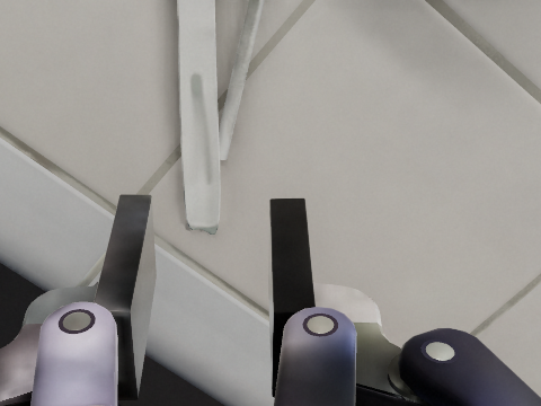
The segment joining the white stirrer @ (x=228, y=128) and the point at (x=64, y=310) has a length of 10.6cm.
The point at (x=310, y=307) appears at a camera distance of 14.9cm.
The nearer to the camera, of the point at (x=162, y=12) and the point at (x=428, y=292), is the point at (x=162, y=12).
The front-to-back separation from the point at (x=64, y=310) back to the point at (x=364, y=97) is 9.7cm.
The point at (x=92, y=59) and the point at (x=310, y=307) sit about 11.5cm from each other.
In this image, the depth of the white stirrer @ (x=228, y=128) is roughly 23.8cm.
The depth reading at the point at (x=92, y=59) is 23.2cm.
